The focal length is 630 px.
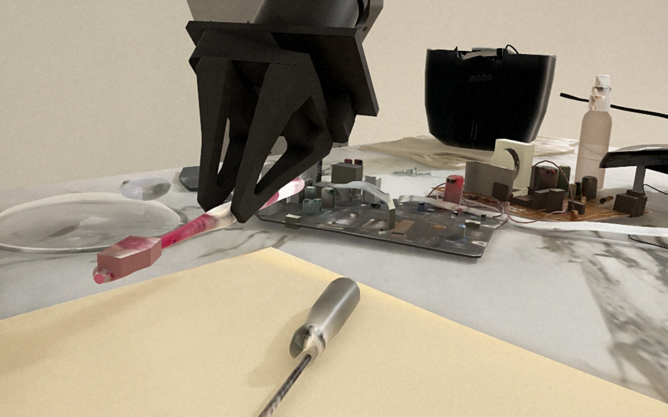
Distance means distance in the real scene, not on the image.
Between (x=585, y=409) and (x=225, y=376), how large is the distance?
14.8 centimetres

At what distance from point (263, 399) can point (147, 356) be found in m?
0.063

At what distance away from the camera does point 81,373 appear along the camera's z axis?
0.862 ft

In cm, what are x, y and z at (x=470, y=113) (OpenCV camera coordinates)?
(19.2, -13.3, 88.1)

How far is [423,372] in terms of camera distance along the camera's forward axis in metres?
0.276

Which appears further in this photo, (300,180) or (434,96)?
(434,96)

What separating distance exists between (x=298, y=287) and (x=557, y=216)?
29.7 cm

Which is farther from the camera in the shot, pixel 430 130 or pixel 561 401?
pixel 430 130

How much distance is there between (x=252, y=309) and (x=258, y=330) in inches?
0.97

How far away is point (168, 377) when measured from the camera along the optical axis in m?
0.263

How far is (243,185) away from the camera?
0.315 meters

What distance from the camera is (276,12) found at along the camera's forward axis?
0.350 meters

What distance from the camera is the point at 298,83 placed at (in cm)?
31.6

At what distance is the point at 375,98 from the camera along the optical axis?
366mm

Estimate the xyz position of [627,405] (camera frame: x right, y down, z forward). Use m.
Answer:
(0.120, 0.081, 0.257)

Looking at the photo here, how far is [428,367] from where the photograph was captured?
0.917 feet

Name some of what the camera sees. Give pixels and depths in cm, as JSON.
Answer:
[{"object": "black appliance housing", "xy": [482, 114], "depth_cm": 87.5}, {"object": "screwdriver", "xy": [330, 313], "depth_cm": 29.8}, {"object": "pink toothbrush", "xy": [120, 262], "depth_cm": 24.3}, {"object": "black appliance base cover", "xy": [657, 158], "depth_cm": 61.2}]

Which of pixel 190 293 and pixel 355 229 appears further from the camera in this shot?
pixel 355 229
